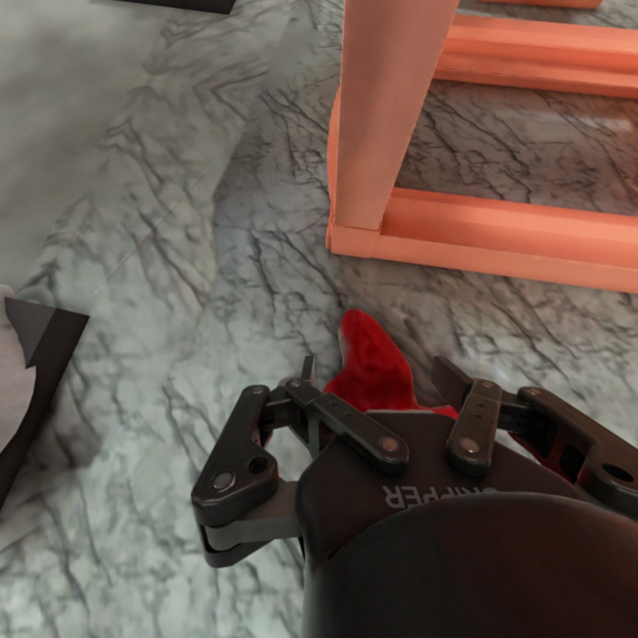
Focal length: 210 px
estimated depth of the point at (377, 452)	6.2cm
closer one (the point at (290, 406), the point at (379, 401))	the point at (290, 406)
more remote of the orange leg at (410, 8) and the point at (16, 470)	the point at (16, 470)
